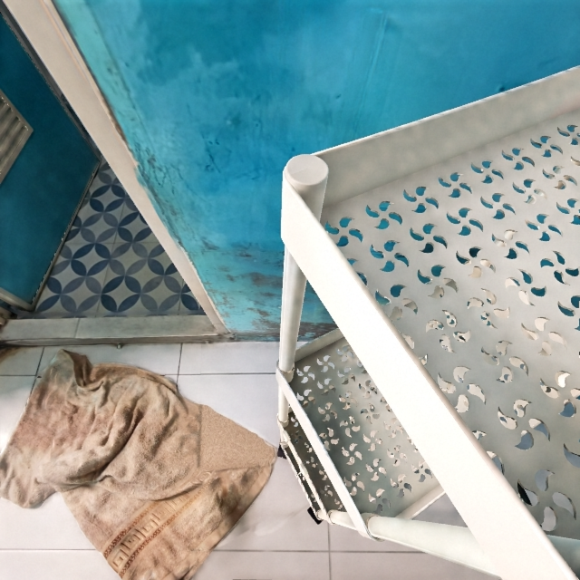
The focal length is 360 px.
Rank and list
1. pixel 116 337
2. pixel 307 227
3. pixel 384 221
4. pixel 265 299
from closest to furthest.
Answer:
1. pixel 307 227
2. pixel 384 221
3. pixel 265 299
4. pixel 116 337

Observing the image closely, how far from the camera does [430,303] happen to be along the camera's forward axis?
0.596 ft

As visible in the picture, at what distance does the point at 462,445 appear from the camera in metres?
0.115

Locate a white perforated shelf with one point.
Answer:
(439, 152)

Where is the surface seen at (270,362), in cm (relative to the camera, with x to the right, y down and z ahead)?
(-5.4, 20.1, 99.7)

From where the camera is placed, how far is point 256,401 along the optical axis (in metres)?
0.953

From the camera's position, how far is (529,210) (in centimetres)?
21.8

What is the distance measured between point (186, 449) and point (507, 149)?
0.907 m

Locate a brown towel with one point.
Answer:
(125, 462)

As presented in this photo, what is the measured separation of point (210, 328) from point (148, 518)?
1.543 ft

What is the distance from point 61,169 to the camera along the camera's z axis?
1.126m

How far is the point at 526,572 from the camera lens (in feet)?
0.367

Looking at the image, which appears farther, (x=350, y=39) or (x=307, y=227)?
(x=350, y=39)

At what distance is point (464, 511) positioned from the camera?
0.437ft

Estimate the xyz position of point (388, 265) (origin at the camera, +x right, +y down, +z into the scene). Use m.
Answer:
(0.173, -0.044, 0.630)

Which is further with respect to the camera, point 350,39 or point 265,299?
point 265,299

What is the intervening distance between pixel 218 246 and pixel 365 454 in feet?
1.219

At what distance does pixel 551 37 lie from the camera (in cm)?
28.7

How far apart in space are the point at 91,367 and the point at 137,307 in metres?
0.203
